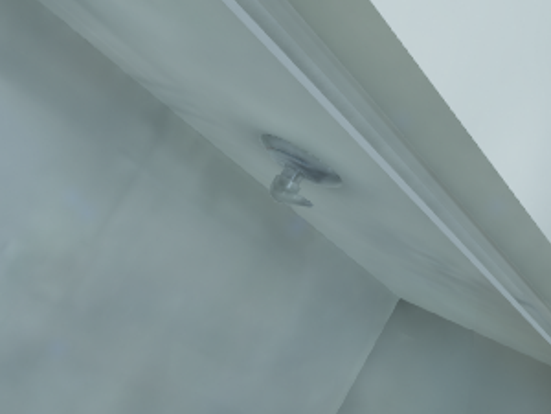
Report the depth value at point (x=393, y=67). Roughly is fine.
82cm.
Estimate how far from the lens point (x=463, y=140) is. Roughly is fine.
91cm.
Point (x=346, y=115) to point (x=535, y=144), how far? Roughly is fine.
25cm.
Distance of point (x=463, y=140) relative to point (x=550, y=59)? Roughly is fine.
16cm.
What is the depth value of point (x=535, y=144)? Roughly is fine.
98cm.
